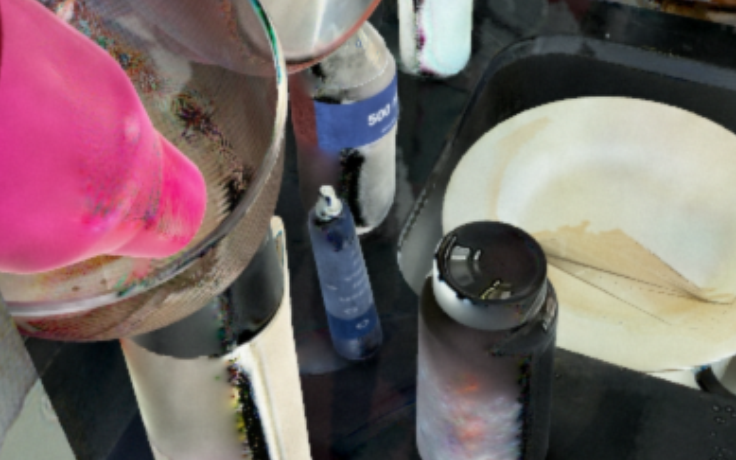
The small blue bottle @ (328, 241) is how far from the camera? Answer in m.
Roughly 0.627 m

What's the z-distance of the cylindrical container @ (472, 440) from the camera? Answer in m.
Roughly 0.601 m

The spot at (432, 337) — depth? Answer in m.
Roughly 0.561 m

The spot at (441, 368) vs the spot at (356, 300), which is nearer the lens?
The spot at (441, 368)

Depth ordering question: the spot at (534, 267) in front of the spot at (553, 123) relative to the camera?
Yes

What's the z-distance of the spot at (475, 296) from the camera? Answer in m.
Roughly 0.538 m

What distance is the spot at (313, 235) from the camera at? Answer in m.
Roughly 0.631 m

